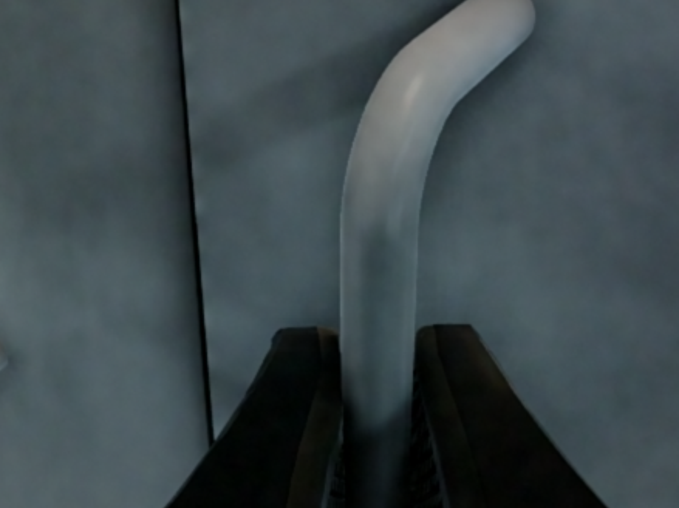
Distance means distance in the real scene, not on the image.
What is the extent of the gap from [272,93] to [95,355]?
0.06 m

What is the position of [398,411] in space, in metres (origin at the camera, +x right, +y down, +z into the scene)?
(0.005, 0.014, 0.100)

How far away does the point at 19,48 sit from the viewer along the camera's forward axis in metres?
0.14

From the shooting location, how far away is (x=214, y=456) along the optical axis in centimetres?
9.0

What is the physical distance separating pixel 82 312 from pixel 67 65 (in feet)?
0.12

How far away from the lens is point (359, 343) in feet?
0.32

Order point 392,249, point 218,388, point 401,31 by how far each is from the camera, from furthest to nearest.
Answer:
point 218,388
point 401,31
point 392,249

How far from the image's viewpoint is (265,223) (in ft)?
0.44

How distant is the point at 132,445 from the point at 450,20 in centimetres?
9.6

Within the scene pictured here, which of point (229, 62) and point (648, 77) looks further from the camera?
point (229, 62)

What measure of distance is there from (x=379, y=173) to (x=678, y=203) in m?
0.04

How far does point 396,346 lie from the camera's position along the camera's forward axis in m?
0.10

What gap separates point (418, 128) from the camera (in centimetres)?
9.0

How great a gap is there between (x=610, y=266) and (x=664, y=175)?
1.2cm

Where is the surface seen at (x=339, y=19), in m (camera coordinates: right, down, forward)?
(0.000, -0.024, 0.117)

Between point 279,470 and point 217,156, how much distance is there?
53mm

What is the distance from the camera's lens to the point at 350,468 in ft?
0.34

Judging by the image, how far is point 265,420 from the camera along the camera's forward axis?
0.10 m

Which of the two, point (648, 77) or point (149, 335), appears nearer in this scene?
point (648, 77)

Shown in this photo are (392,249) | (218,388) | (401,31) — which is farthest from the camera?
(218,388)

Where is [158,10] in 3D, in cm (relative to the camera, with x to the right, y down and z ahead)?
(-2.0, -2.8, 13.2)

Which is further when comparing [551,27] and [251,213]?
[251,213]

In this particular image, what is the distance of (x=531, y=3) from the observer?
107 millimetres
